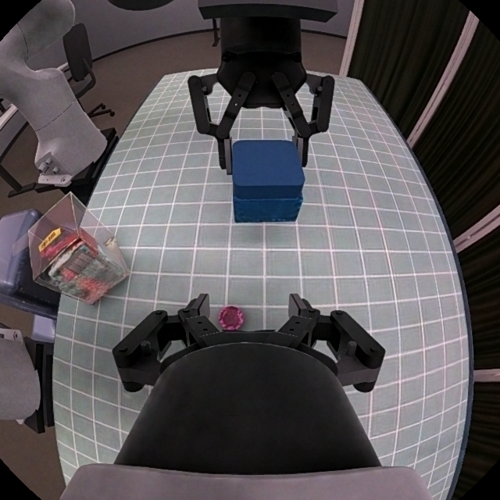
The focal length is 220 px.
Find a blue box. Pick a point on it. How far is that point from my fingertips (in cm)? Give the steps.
Where the fingertips would meet: pixel (249, 304), depth ≈ 19.1 cm
Blue box: pixel (273, 184), depth ≈ 17.5 cm
Forward = object depth - fingertip depth = 17.5 - 19.1 = -1.6 cm
Right of the fingertips ≈ 1.9 cm
Down from the fingertips ≈ -10.0 cm
Distance = √(forward² + right² + down²) = √((-1.6)² + 1.9² + (-10.0)²) = 10.3 cm
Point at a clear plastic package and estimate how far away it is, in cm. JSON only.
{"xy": [78, 263], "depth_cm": 20.3}
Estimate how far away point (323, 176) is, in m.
0.359
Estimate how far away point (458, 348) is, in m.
0.229
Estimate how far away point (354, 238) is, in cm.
31.0
